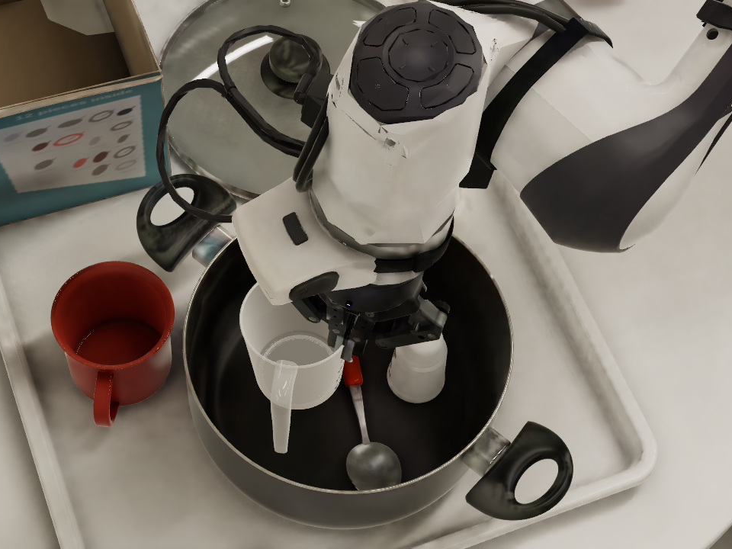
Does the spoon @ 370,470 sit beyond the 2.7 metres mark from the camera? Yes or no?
no
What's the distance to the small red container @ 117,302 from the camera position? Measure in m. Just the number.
1.202
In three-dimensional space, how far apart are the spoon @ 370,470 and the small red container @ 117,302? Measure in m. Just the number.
0.240
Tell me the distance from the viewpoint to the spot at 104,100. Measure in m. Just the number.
1.162
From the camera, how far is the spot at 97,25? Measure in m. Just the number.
1.372
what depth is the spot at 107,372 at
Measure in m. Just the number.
1.131
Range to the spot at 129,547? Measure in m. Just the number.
1.136
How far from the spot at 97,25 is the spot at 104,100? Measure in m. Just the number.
0.232
